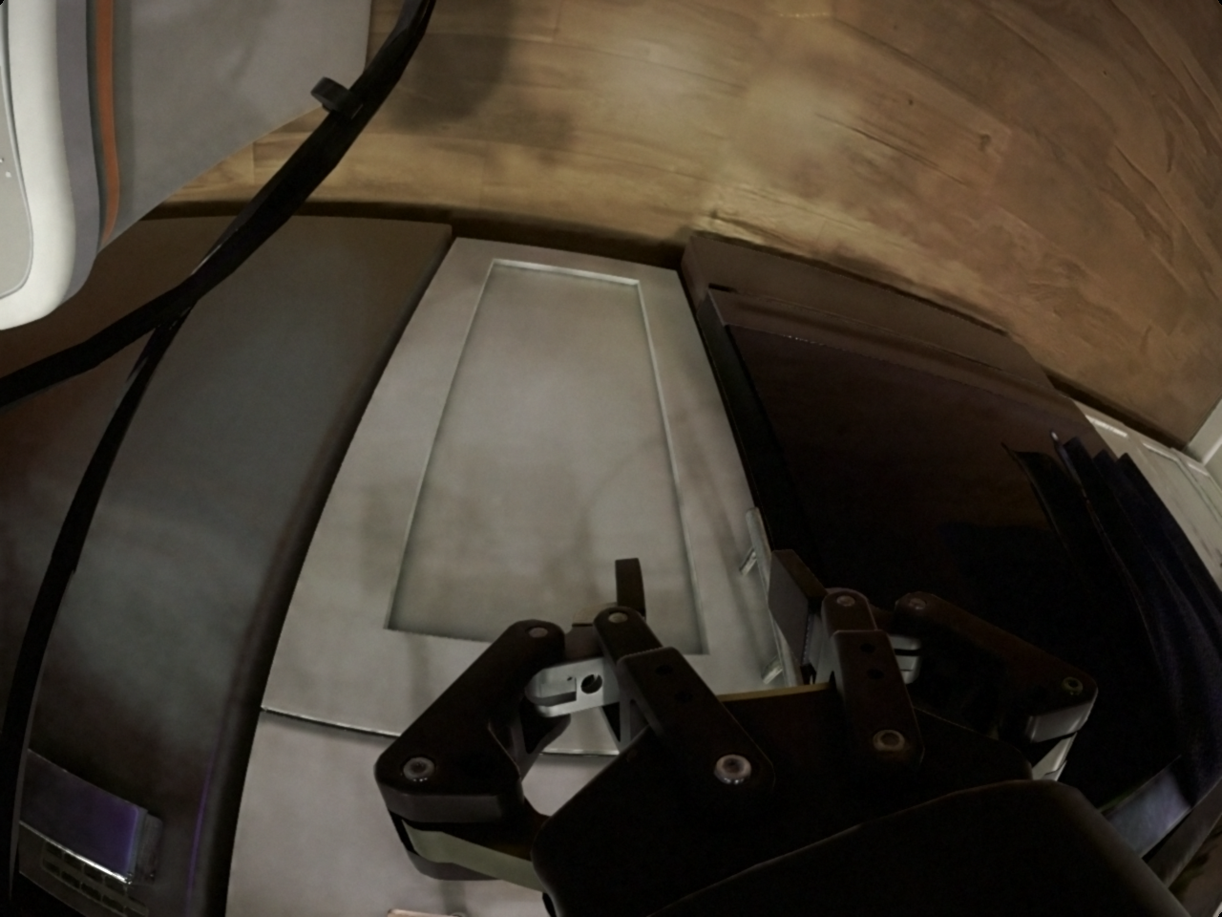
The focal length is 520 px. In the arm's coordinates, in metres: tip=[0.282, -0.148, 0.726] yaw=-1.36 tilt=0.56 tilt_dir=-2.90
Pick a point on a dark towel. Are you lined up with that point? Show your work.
Dark towel: at (1133, 584)
Spot straight below the gripper: (614, 153)
Gap right in the picture ≈ 0.375 m
Gap up in the picture ≈ -0.109 m
Picture right, in the arm's axes = (cos(yaw), sin(yaw)) = (cos(-1.36), sin(-1.36)) = (0.209, -0.978)
Picture up, in the arm's axes = (-sin(yaw), cos(yaw)) = (0.978, 0.209)
Move = gap right · picture right + gap up · picture up = 0.375 · (0.209, -0.978) + (-0.109) · (0.978, 0.209) = (-0.028, -0.390) m
Goal = tip + move = (0.282, -0.148) + (-0.028, -0.390) = (0.254, -0.538) m
Length of the move = √((-0.028)² + (-0.390)²) = 0.391 m
Lined up (within 0.02 m)? 0.391 ≥ 0.02, so no
